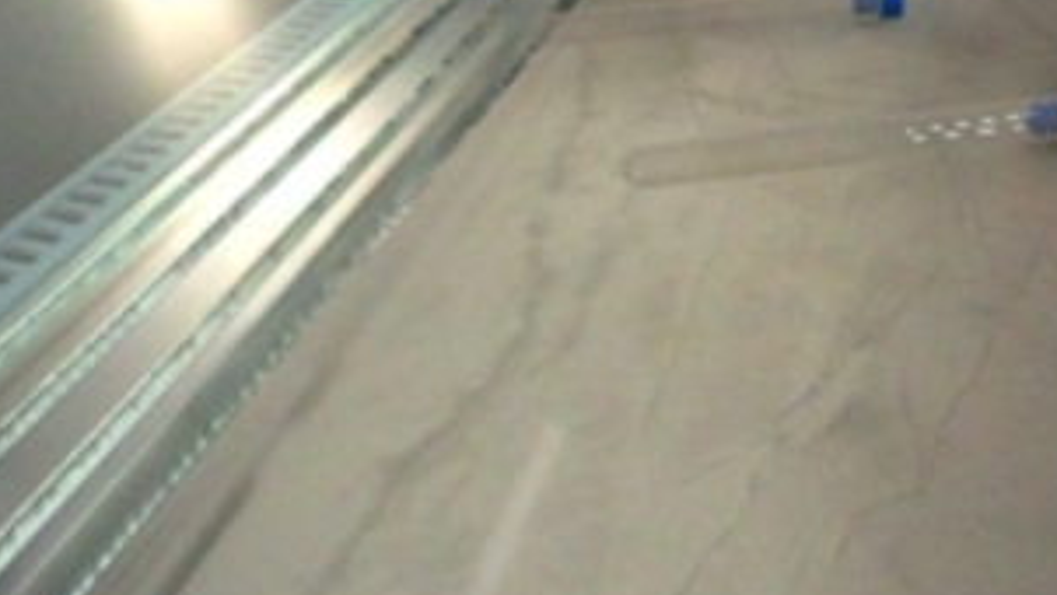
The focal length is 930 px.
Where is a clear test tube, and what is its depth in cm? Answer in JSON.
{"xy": [754, 15], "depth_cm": 39.9}
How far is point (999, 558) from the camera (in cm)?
20.2
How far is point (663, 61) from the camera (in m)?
0.40
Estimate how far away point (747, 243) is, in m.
0.29
